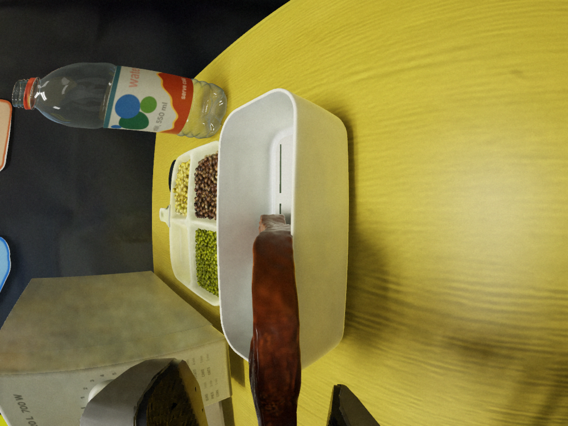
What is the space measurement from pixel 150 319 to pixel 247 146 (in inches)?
8.26

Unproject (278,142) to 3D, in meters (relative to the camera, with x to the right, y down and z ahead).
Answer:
(-0.004, -0.051, 0.182)

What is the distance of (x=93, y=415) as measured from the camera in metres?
0.034

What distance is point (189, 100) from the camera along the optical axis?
217 mm

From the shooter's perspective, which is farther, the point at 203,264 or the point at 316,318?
the point at 203,264

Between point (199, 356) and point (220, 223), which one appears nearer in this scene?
point (220, 223)

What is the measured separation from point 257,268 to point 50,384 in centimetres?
20.1

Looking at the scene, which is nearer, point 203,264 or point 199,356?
point 199,356

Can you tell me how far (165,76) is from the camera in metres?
0.202

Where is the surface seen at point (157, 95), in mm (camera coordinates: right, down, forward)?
(-114, -106, 196)

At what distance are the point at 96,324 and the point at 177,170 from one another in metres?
0.219

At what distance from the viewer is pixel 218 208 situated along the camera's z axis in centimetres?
15.9

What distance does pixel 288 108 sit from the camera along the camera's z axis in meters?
0.140

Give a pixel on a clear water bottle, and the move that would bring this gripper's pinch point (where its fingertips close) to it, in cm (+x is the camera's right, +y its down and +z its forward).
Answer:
(81, 105), offset (-16.4, -15.7, 7.4)

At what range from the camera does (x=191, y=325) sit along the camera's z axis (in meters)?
0.236

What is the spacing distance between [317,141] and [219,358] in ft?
0.691

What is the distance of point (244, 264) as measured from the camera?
0.172 meters

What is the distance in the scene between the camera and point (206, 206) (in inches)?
9.67

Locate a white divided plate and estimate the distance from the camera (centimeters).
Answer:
[181,244], 33.4 centimeters
